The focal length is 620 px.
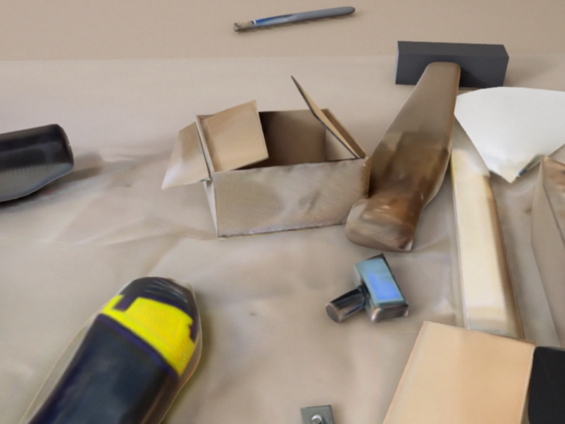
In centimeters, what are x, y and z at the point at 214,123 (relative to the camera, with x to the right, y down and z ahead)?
(-3.8, -4.9, 34.8)

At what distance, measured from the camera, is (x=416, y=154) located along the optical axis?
35.6 cm

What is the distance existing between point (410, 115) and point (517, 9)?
1.009ft

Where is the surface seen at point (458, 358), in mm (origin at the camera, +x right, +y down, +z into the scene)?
(67, 56, 236)

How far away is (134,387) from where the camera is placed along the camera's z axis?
0.232m

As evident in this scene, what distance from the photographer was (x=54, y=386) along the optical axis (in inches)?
9.10

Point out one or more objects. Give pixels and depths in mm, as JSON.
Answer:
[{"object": "flat white pointed scrap", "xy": [521, 130], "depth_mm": 404}, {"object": "brown wooden handle", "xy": [422, 145], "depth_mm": 363}, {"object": "small brown cardboard box", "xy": [256, 149], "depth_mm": 319}, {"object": "blue pen", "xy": [317, 12], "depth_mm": 591}]

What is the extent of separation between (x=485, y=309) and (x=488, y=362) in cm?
4.6

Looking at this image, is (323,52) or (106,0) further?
(106,0)

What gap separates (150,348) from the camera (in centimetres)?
23.9

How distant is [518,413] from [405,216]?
0.123m

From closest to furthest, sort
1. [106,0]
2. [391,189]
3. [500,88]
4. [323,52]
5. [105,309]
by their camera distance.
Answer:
[105,309] < [391,189] < [500,88] < [323,52] < [106,0]

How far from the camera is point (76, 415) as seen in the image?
22.2cm

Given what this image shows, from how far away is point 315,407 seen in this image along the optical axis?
24.1 cm

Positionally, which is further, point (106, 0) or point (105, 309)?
point (106, 0)

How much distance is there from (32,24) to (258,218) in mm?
395

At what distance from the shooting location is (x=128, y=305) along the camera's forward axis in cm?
25.5

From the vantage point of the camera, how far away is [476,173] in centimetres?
36.4
